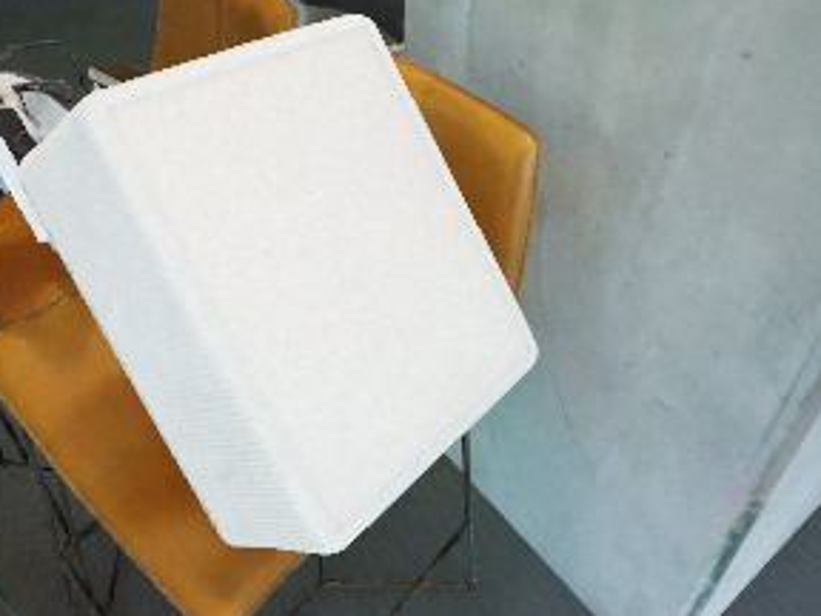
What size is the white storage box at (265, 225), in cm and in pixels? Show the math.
True size: about 35.5 cm
Edges: (175, 65), (410, 482)
Apparent size = sqrt((410 - 175)^2 + (482 - 65)^2) = 479 px
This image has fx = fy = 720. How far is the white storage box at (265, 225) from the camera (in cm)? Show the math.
Distance = focal length * true size / apparent size = 720 * 35.5 / 479 = 53.4 cm
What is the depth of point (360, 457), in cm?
53.5
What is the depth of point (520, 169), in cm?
76.9
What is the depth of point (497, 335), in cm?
65.2
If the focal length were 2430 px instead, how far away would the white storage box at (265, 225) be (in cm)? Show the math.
Distance = focal length * true size / apparent size = 2430 * 35.5 / 479 = 180.1 cm
